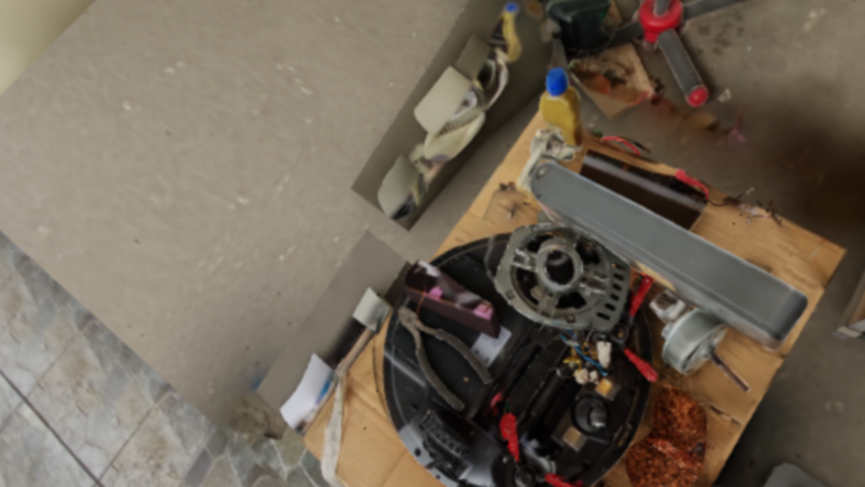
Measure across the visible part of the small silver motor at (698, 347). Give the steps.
Actual size ≈ 7.3 cm
Edges: (684, 374), (715, 318)
Size in the image = √((715 − 684)² + (374 − 318)²) = 64 px
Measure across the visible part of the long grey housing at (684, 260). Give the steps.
Actual size ≈ 33.6 cm
Edges: (534, 171), (795, 327)
Size in the image = √((795 − 534)² + (327 − 171)²) = 304 px
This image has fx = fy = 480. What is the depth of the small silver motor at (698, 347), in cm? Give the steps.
Distance from the camera = focal length × actual size / size in the image = 480 × 7.3 / 64 = 54.8 cm
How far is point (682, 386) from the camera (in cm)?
58.9
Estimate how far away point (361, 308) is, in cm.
70.9
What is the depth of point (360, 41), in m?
1.502
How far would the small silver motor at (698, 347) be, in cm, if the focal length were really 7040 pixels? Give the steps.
Distance from the camera = focal length × actual size / size in the image = 7040 × 7.3 / 64 = 803.0 cm
